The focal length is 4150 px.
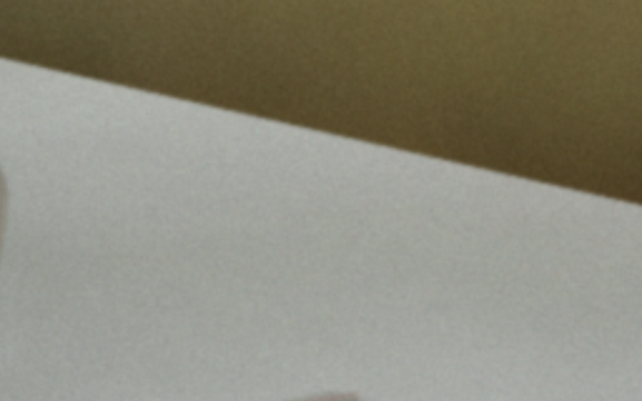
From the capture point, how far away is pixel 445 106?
0.766 m

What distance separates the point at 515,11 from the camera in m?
0.746

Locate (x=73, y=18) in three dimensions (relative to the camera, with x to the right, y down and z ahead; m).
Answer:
(-0.051, -0.038, 0.865)

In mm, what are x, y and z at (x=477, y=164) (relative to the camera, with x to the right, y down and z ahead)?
(29, -7, 760)

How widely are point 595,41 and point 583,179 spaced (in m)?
0.025

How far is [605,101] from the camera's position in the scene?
72.8cm

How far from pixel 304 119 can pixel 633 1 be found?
4.05 inches

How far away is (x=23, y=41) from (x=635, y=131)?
0.199 metres

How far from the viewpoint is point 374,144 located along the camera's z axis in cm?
78.5

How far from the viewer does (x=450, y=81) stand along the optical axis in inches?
30.08

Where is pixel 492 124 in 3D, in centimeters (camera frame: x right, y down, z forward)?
(3.1, -1.4, 75.5)

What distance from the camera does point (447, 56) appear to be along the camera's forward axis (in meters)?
0.764

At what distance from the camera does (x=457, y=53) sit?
0.761 meters

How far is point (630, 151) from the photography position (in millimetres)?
725

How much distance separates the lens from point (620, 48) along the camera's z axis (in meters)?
0.723
